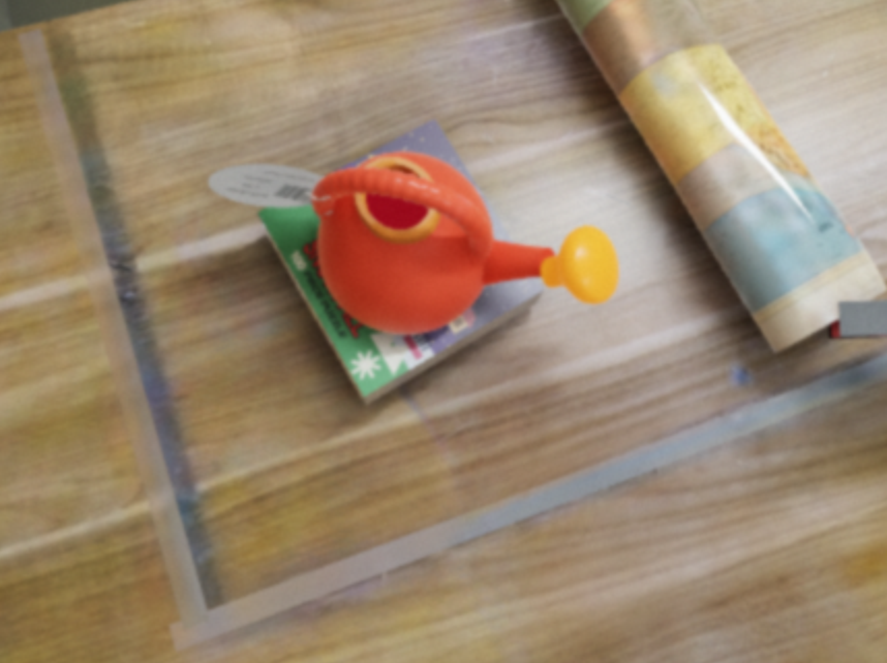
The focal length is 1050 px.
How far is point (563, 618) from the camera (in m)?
0.746
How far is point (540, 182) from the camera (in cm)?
84.4
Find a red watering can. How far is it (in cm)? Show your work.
Pixel: (371, 234)
Edges: (407, 153), (422, 332)
Size in pixels = √((422 - 407)² + (332 - 153)²) = 180 px
Physical size ≈ 12.5 cm
Depth = focal length · physical size / size in pixels = 1050 · 12.5 / 180 = 72.9 cm
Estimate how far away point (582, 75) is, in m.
0.877
